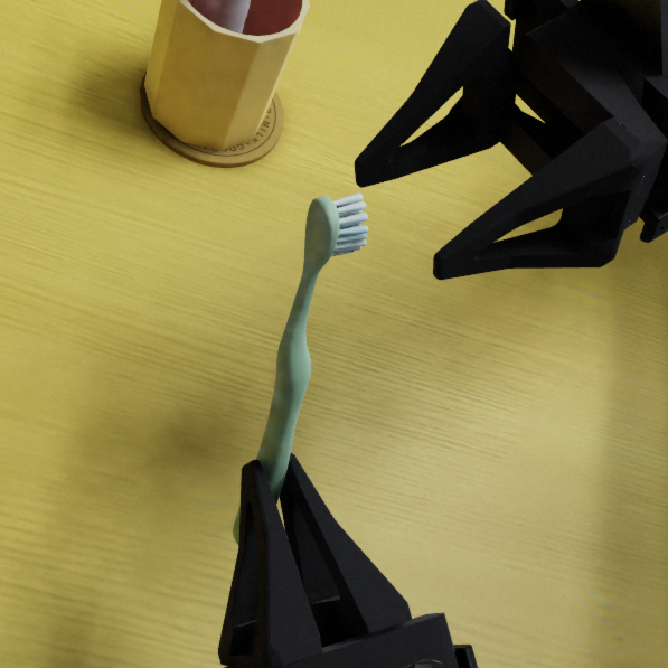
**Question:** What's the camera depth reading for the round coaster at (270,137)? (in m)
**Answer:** It's about 0.672 meters away.

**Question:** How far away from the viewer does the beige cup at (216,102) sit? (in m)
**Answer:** Roughly 0.611 meters.

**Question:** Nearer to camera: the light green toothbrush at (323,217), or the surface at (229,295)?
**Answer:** The light green toothbrush at (323,217) is nearer the lens.

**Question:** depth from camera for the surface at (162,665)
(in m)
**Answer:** About 0.500 meters.

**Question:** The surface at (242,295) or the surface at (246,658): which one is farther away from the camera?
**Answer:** The surface at (242,295) is farther.

